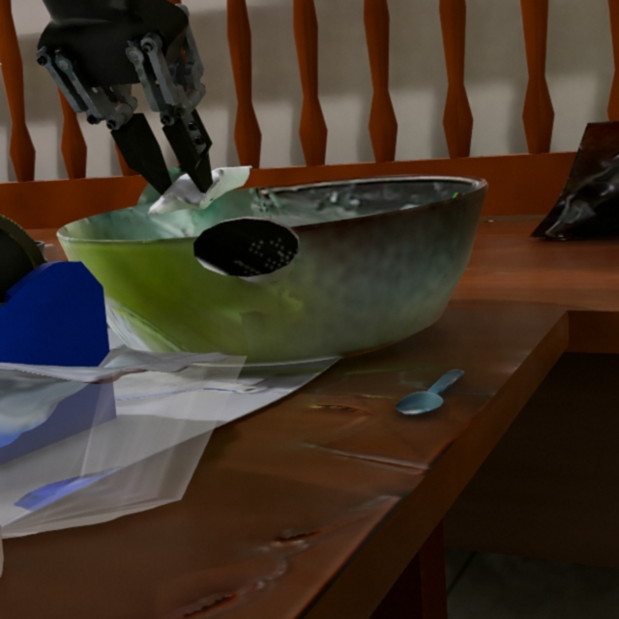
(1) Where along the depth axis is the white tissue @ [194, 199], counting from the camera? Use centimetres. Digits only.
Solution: 61.1
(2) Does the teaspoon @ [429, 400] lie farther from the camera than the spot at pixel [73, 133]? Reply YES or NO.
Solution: NO
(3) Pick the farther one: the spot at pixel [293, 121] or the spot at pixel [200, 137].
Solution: spot at pixel [293, 121]
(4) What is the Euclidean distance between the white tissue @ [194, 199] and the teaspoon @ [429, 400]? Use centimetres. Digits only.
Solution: 21.7
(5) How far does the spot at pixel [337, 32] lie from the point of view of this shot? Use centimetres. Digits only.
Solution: 155.6
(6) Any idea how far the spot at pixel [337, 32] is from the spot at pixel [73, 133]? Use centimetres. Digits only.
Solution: 46.0
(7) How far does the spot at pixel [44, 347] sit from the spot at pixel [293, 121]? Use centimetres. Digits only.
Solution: 121.3
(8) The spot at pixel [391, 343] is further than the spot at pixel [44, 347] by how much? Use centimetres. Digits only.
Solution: 15.4
